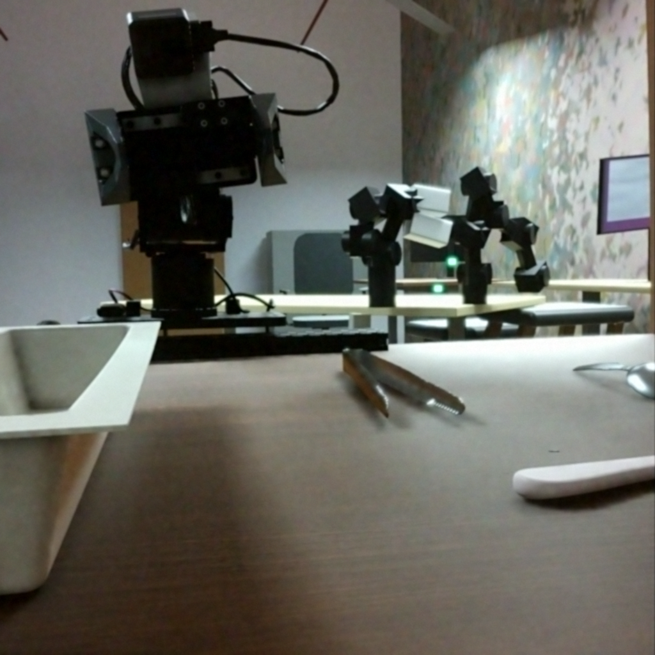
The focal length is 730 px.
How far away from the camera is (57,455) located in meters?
0.185

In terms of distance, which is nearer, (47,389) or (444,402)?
(444,402)

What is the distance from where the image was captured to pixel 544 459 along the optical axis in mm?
319

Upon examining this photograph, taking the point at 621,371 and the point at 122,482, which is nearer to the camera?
the point at 122,482

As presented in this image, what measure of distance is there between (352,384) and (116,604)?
0.359 m

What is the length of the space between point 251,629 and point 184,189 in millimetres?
430

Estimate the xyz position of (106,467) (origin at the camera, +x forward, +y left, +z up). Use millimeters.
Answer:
(320, 97, -61)

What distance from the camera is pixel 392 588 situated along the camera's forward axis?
0.634 feet

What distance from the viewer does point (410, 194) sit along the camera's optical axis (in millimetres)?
1786

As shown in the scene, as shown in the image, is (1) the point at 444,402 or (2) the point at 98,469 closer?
(2) the point at 98,469

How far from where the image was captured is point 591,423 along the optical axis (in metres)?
0.390

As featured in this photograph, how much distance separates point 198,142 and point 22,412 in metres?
0.241

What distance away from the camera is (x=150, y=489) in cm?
28.6

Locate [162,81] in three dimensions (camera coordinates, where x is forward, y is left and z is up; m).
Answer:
(0.559, 0.126, 0.188)

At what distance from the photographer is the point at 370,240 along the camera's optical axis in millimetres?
1767

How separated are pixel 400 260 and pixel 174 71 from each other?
1.318m

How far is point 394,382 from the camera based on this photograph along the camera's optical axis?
0.522 metres
